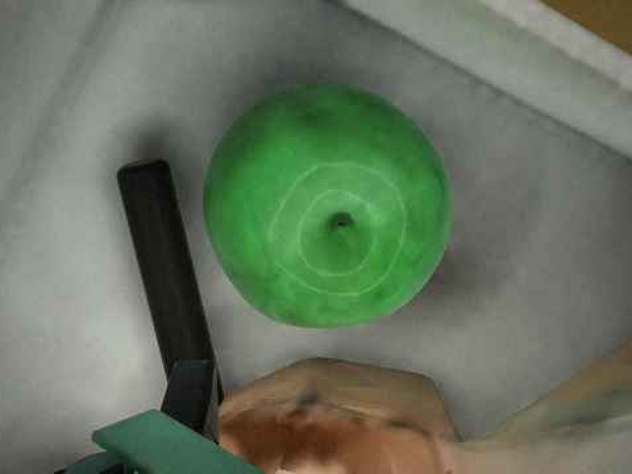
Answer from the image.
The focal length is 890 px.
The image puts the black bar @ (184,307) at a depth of 31.0 cm.
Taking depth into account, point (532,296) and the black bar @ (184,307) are 13.0 cm apart.
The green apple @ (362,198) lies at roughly 25.0 cm from the camera.
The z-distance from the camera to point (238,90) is 31.3 cm.
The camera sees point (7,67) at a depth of 23.9 cm.
